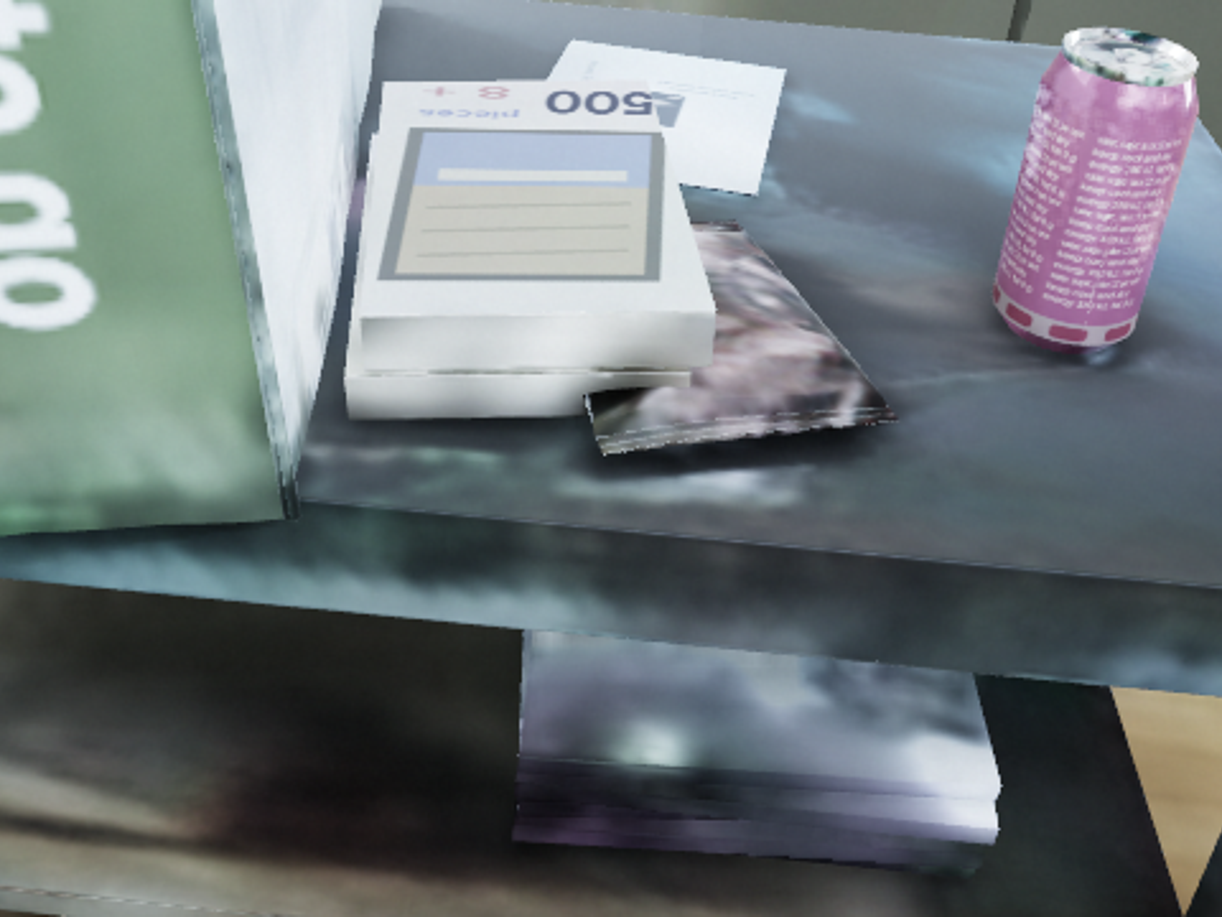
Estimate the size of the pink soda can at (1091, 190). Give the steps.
Real size ≈ 13.1 cm
Edges: (1047, 348), (1137, 31)
Apparent size = √((1137 - 1047)² + (348 - 31)²) = 330 px
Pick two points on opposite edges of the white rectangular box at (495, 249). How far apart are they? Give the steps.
Real size ≈ 12.8 cm
Edges: (359, 251), (697, 247)
Apparent size = √((697 - 359)² + (251 - 247)²) = 338 px
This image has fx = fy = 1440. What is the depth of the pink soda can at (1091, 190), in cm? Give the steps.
Distance = focal length · real size / apparent size = 1440 · 13.1 / 330 = 57.2 cm
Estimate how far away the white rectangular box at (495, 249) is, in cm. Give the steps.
Distance = focal length · real size / apparent size = 1440 · 12.8 / 338 = 54.5 cm
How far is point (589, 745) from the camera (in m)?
0.691
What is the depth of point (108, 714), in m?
0.771
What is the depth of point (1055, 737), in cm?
80.1
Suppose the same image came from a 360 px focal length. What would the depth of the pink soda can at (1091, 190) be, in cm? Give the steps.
Distance = focal length · real size / apparent size = 360 · 13.1 / 330 = 14.3 cm
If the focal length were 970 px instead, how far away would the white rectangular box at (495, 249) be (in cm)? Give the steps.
Distance = focal length · real size / apparent size = 970 · 12.8 / 338 = 36.7 cm
